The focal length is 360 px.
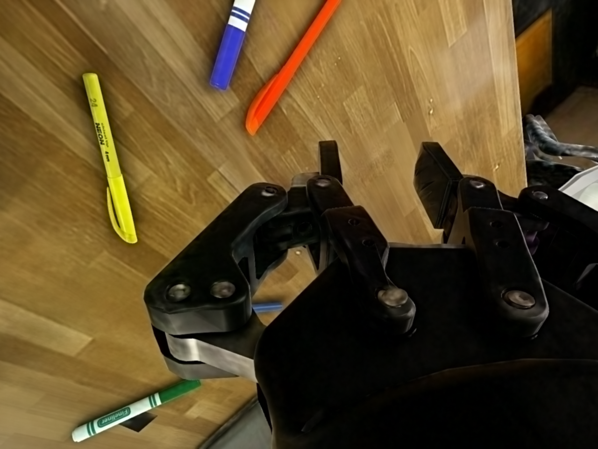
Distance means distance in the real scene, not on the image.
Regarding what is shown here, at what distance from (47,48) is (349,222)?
0.25 meters

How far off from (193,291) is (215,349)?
0.01 metres

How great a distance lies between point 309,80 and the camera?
0.33 meters

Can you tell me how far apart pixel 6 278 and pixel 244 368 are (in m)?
0.30

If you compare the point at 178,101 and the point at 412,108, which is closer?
the point at 178,101

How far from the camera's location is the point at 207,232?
0.326 feet

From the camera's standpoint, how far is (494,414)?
1.47 inches

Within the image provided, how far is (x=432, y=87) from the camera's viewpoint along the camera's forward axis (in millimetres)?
407

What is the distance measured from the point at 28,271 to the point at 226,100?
0.699ft

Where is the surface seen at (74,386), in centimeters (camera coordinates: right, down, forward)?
(-23.0, 16.5, 37.1)

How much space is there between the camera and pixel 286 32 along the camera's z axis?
0.30m

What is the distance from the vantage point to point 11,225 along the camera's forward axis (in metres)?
0.27

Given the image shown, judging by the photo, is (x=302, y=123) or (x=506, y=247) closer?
(x=506, y=247)

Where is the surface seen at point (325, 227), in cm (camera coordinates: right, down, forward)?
(0.8, 0.1, 10.3)

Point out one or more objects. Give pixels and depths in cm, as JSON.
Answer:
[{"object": "yellow highlighter", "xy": [104, 144], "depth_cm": 26.6}, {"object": "orange marker", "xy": [307, 42], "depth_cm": 30.2}, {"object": "white marker", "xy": [125, 411], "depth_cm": 41.0}]

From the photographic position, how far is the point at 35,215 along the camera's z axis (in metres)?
0.28

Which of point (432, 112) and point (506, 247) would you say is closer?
point (506, 247)

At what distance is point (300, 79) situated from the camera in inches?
12.84
